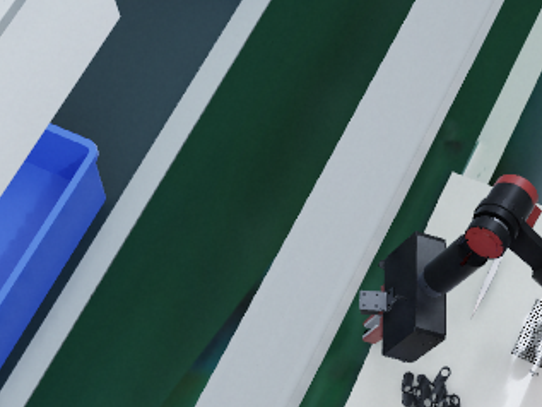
Estimate the distance between the camera and the spot at pixel (327,72). Give it in centimeters.
196
Distance between the spot at pixel (471,151) and the spot at pixel (146,399) please
Give it in centimeters.
60
Which is the more distant of the spot at pixel (525,224) and the spot at pixel (204,298)?
spot at pixel (204,298)
Taking depth into account, what's the distance between the spot at pixel (525,224) and the spot at pixel (67,65), in centimeters?
58
